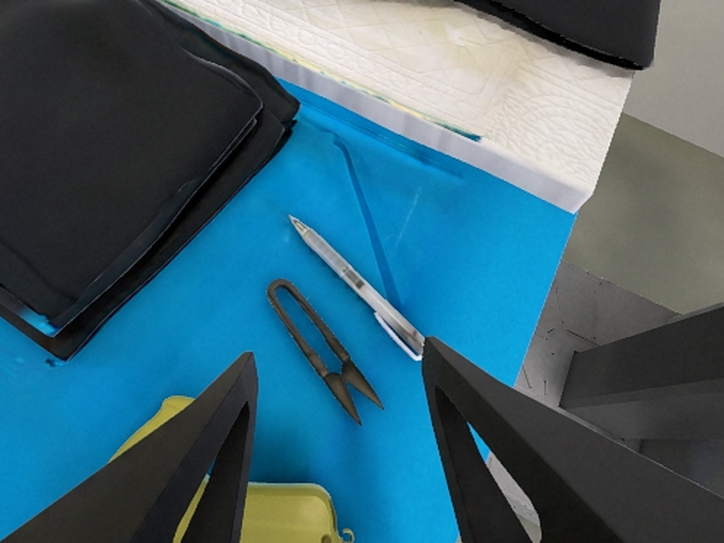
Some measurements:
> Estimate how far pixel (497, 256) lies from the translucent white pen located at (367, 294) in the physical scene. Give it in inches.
4.0 inches
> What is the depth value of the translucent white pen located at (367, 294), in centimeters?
24.3 centimeters
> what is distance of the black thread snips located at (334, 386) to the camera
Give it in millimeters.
221 millimeters
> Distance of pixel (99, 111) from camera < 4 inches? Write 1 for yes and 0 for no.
0
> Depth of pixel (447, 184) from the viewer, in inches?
11.8 inches
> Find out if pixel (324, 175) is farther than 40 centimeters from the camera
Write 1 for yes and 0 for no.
0
